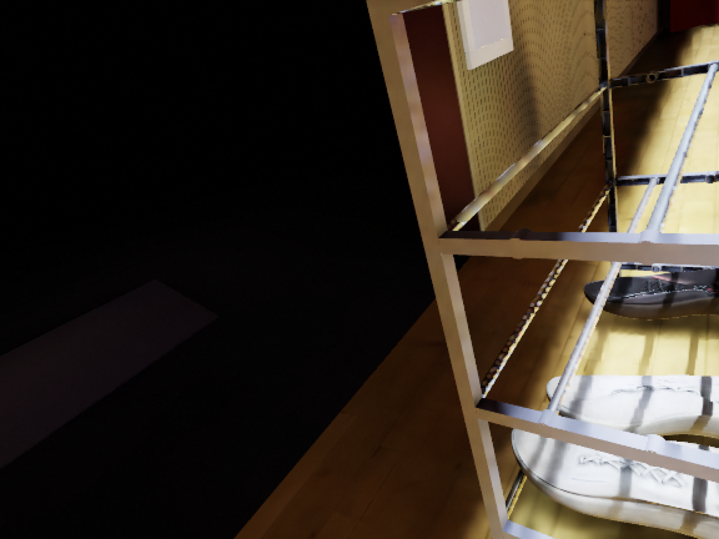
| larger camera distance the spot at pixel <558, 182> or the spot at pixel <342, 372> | spot at pixel <558, 182> |
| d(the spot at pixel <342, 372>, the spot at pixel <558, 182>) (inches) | 37.9 |
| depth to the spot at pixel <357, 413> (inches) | 29.5 |
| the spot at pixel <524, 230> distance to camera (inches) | 12.5 |
